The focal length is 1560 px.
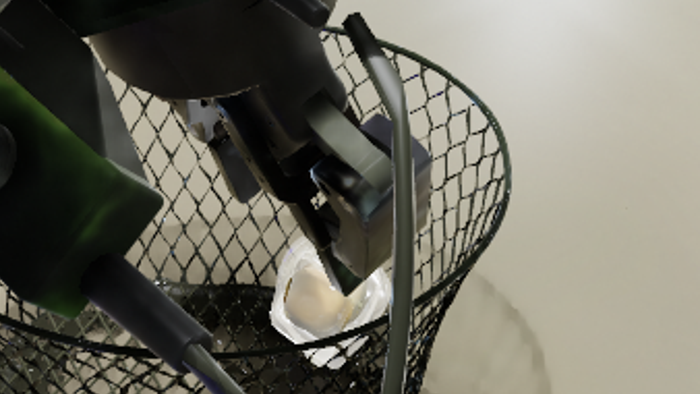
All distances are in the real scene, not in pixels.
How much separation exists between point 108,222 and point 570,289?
1.047ft

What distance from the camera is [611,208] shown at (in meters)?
0.676

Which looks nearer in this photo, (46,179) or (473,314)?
(46,179)

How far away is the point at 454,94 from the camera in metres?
0.737

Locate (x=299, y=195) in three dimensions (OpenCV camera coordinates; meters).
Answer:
(-0.015, 0.000, 0.479)

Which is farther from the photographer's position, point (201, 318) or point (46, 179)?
point (201, 318)

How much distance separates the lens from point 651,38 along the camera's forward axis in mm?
784

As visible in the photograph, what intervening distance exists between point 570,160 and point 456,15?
0.126 meters

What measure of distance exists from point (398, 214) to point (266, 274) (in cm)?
26.2

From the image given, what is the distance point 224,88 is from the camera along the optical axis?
1.387 feet

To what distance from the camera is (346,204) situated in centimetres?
43.5

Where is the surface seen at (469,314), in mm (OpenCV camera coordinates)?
(47, 46, 620)

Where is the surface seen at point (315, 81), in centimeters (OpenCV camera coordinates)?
(-1.0, -3.2, 43.8)

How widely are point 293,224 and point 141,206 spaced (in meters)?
0.303

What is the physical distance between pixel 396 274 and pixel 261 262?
0.874 feet

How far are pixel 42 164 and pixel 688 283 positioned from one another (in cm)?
35.7

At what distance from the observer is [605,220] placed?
2.196 feet

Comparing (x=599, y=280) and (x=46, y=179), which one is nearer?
(x=46, y=179)

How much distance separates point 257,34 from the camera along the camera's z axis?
1.348 ft

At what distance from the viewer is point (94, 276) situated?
0.353 m

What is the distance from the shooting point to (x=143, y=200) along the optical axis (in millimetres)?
355
